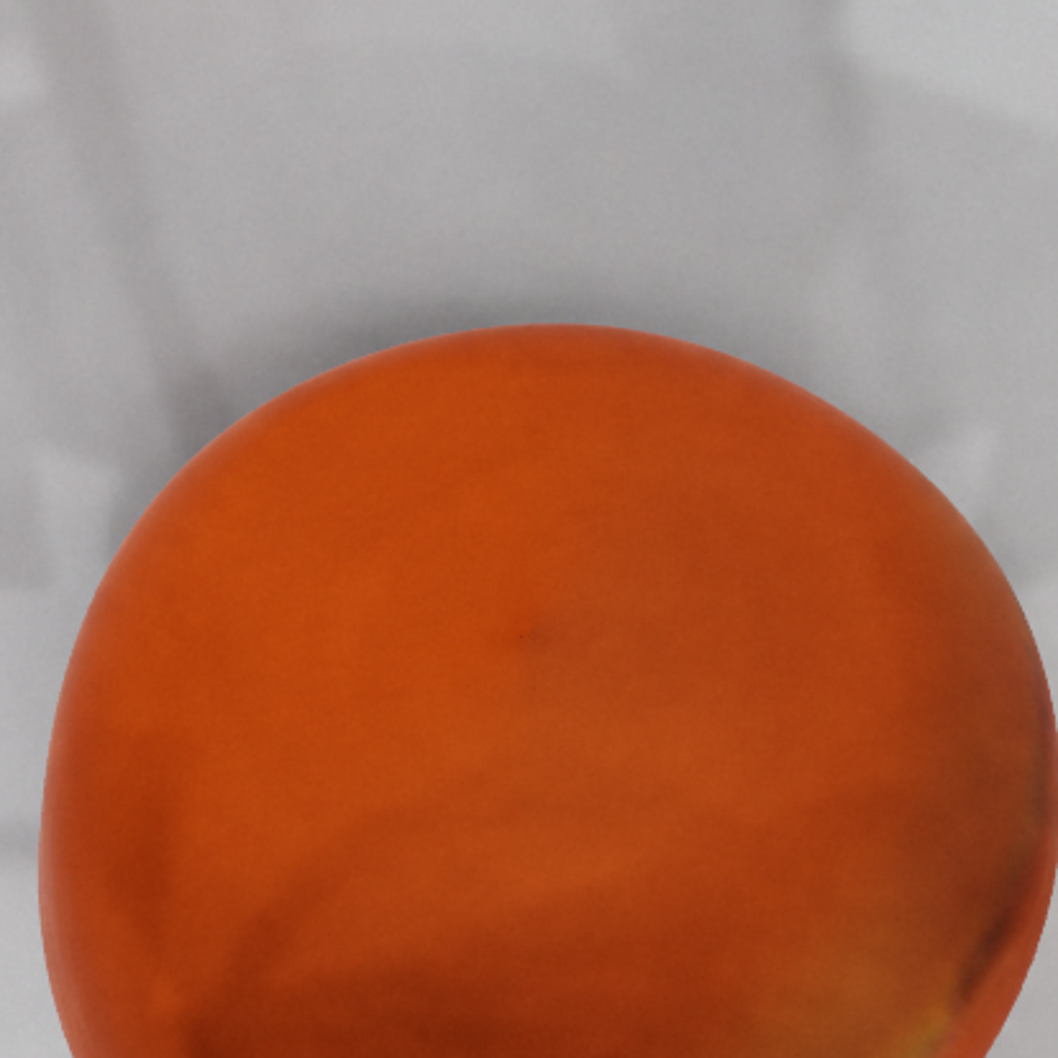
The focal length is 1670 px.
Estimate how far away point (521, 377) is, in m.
0.139
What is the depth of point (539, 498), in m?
0.131
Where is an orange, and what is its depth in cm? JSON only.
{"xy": [488, 928], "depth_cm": 11.2}
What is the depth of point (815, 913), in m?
0.112
